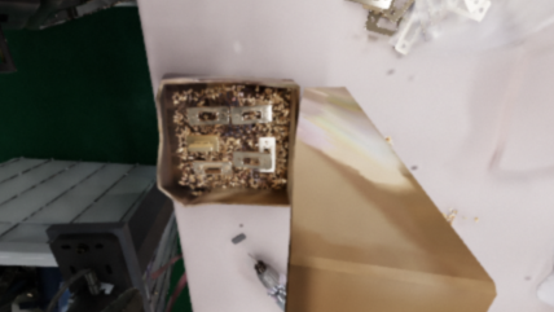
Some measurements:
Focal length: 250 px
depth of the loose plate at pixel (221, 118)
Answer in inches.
9.0 inches.
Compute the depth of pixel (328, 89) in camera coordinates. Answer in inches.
7.5 inches.
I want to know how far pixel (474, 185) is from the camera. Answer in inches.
12.1 inches.
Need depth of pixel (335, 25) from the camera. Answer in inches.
8.7 inches.
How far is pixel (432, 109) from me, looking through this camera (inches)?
10.4 inches.
